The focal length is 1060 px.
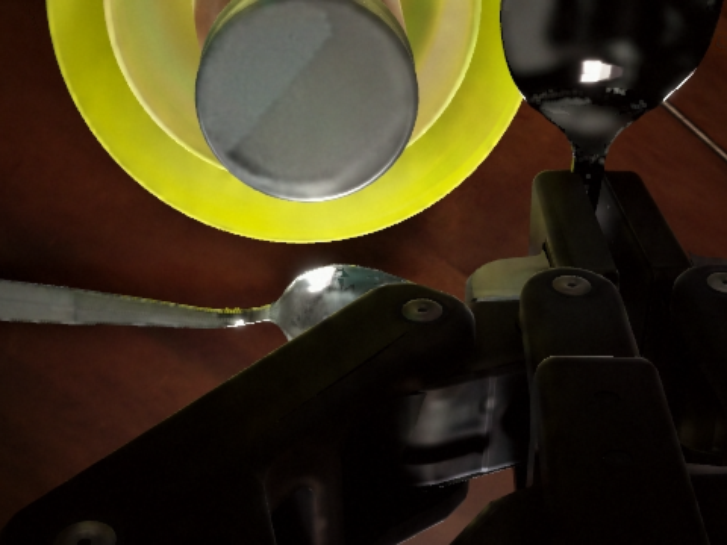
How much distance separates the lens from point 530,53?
15.1 centimetres

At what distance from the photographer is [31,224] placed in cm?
32.1

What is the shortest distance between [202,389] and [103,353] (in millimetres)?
34

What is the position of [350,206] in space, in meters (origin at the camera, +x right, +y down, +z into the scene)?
(-0.003, -0.018, 0.288)

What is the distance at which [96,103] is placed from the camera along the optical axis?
0.265 metres

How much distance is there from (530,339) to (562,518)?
1.37 inches

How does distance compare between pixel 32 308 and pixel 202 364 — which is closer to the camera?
pixel 32 308

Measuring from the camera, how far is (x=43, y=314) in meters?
0.323

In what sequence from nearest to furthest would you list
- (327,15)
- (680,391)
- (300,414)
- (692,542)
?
1. (692,542)
2. (300,414)
3. (680,391)
4. (327,15)

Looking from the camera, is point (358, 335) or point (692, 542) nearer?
point (692, 542)

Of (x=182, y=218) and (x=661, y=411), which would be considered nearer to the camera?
(x=661, y=411)

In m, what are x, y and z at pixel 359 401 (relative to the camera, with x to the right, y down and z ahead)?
(0.000, 0.013, 0.107)

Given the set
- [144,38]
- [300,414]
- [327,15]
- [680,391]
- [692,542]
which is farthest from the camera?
[144,38]

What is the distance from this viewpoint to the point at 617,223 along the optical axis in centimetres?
15.1

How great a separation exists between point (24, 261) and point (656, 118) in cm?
19.9

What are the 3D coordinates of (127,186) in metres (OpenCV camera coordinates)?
(-0.070, -0.026, 0.319)

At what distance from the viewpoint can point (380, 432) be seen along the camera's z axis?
121 millimetres

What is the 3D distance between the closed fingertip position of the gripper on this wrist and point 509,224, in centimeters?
16.6

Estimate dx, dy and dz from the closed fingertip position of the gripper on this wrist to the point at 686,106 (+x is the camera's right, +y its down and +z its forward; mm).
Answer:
(65, -44, 154)

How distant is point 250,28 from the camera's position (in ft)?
0.621

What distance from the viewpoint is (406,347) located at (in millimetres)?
113

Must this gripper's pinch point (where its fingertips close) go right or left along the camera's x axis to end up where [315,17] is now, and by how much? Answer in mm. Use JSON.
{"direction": "left", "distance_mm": 43}

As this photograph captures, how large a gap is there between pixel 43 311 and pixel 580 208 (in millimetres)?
216

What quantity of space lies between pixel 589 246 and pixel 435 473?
0.125 ft

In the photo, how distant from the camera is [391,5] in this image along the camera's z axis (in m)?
0.210

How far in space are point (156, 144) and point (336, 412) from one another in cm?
19.1

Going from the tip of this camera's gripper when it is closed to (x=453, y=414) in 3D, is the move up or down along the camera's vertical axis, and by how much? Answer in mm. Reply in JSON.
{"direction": "down", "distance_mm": 24}
